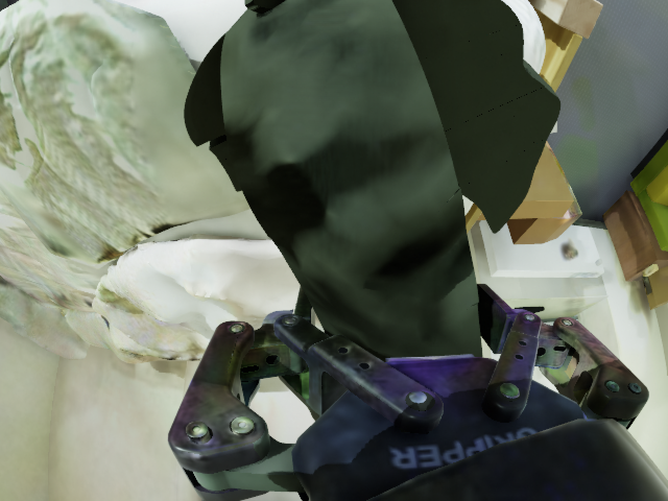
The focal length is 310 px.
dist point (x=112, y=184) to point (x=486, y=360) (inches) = 15.7
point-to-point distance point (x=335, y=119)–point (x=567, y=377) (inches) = 5.3
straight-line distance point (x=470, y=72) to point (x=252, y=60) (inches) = 4.0
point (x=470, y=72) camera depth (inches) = 4.7
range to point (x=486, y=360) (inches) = 3.4
